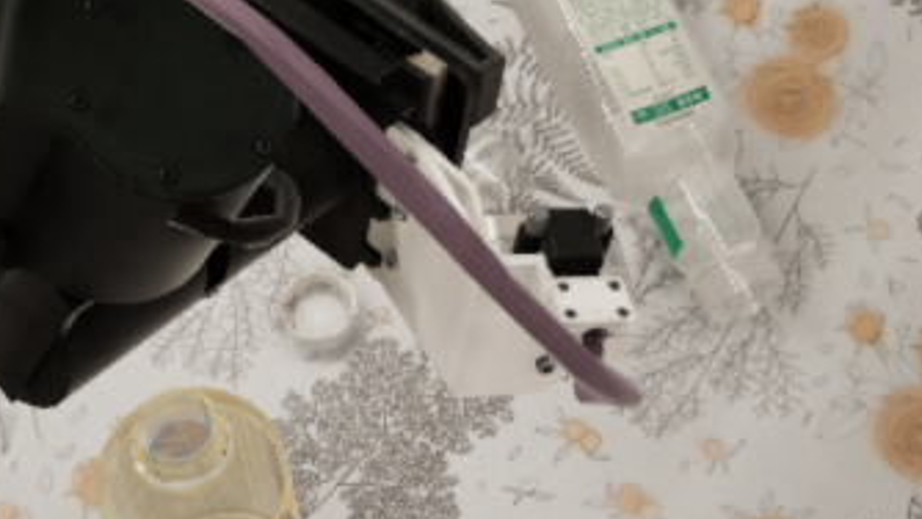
The white bottle cap at pixel (318, 310) is at a depth of 85.4 centimeters.
The true width of the white bottle cap at pixel (318, 310) is 3.3 centimeters.
